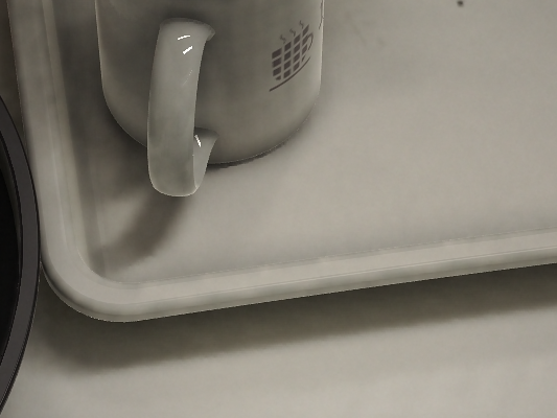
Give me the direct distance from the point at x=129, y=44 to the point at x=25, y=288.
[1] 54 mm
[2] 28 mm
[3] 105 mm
[3] 105 mm

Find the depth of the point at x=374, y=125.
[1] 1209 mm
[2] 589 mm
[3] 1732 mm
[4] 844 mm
[4] 844 mm

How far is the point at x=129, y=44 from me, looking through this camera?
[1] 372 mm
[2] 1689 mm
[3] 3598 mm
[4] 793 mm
[4] 793 mm

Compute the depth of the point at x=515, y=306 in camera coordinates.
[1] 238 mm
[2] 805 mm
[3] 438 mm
[2] 805 mm

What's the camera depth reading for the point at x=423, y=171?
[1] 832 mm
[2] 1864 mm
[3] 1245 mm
[1] 832 mm

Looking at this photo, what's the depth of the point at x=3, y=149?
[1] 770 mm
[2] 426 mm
[1] 770 mm

